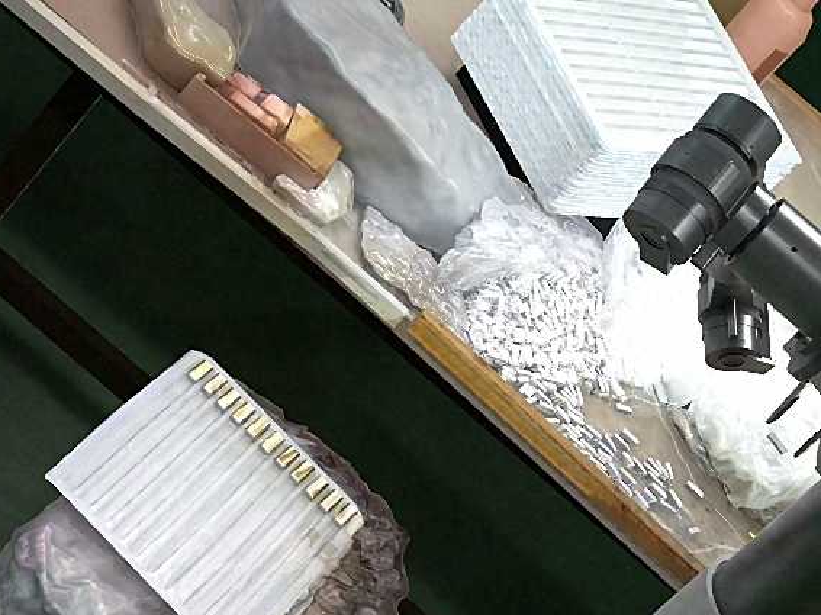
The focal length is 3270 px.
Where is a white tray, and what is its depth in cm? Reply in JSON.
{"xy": [155, 505], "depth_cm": 382.4}
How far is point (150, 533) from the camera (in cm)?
378.8
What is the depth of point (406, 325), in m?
4.057
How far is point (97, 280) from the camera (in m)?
4.777
